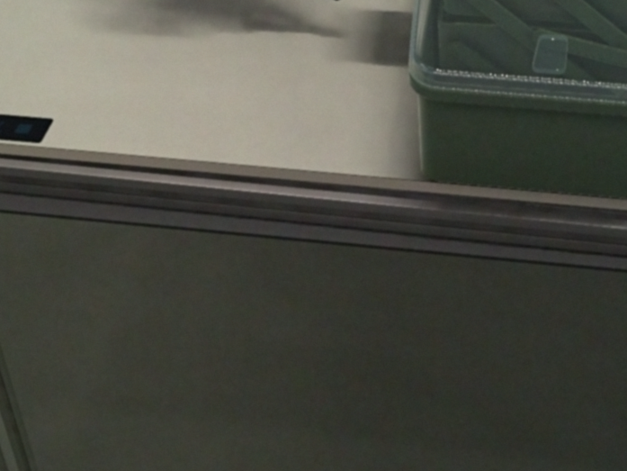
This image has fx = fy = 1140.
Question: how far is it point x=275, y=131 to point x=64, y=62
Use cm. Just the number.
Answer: 22.6

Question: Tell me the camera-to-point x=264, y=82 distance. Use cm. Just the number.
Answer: 104.1

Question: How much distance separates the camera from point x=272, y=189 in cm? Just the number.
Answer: 95.7

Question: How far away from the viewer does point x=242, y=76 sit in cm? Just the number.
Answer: 104.7

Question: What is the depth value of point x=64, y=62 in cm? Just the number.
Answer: 106.4

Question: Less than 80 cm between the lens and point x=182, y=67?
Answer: no

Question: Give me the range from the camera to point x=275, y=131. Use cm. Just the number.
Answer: 98.9

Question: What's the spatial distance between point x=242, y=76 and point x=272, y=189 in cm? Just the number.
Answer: 14.3

